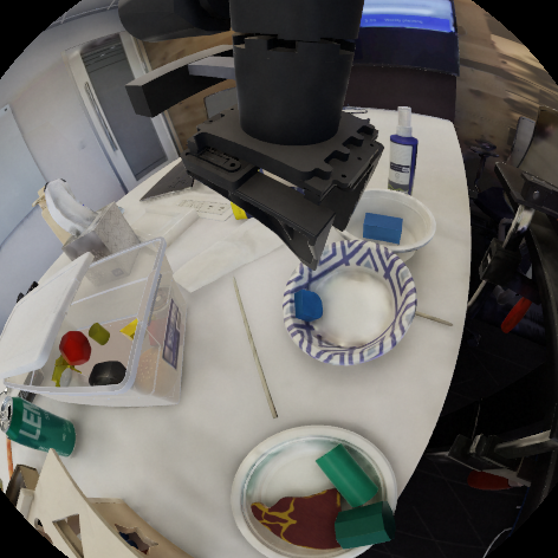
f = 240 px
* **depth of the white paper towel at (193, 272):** 0.381 m
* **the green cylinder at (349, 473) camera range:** 0.143 m
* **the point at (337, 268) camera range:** 0.297 m
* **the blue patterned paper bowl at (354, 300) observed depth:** 0.275 m
